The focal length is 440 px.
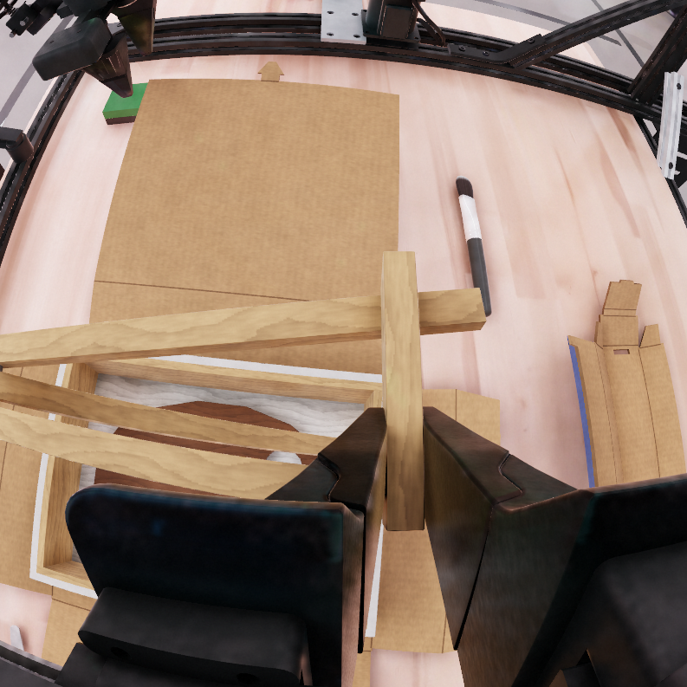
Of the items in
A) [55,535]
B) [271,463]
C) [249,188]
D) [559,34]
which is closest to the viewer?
[271,463]

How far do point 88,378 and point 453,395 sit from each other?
0.810ft

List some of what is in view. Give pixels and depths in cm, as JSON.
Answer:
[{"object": "black paintbrush", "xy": [481, 275], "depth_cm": 33.0}, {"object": "cardboard box", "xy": [620, 399], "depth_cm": 31.9}, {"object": "easel", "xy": [454, 310], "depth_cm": 12.4}]

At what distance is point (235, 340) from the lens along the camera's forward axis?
4.87 inches

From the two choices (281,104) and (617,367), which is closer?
(281,104)

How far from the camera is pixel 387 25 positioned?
0.384m

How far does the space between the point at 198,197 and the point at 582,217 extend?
1.156 ft

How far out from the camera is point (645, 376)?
0.328 m

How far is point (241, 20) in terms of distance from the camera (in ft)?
1.356

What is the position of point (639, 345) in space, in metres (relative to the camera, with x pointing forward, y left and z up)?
(0.338, -0.266, -0.003)

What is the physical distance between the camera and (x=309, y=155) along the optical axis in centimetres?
29.8

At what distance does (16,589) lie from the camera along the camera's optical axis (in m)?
0.225

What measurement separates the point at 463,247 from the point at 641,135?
1.220ft

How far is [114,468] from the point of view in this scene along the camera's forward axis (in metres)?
0.112

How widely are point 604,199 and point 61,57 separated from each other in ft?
1.664

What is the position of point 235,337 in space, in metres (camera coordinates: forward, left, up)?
(0.124, 0.031, 0.002)

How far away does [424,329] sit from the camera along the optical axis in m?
0.125
